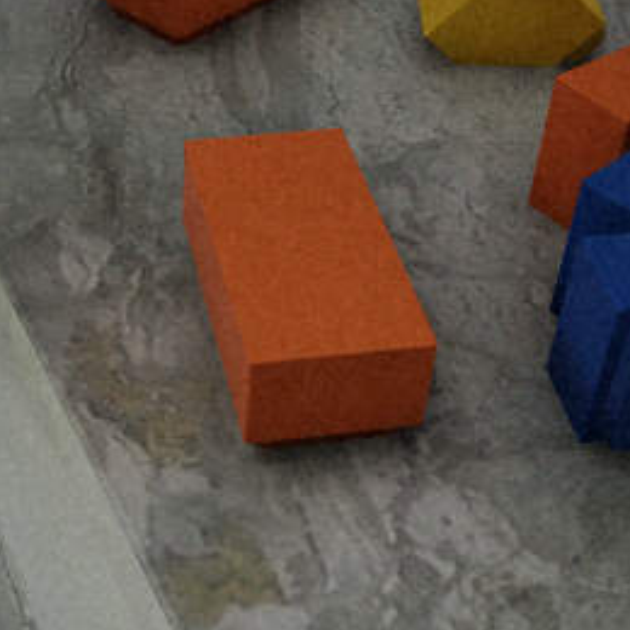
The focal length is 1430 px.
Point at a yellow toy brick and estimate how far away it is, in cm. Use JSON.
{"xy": [480, 18], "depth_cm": 33.6}
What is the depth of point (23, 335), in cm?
27.5
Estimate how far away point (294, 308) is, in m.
0.240
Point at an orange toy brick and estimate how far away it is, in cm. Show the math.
Location: (313, 299)
Endpoints: (208, 309), (399, 257)
Apparent size = √((399 - 208)² + (309 - 257)²) = 198 px
Real size ≈ 3.6 cm
Depth = focal length × real size / apparent size = 1430 × 3.6 / 198 = 26.0 cm
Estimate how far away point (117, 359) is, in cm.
26.5
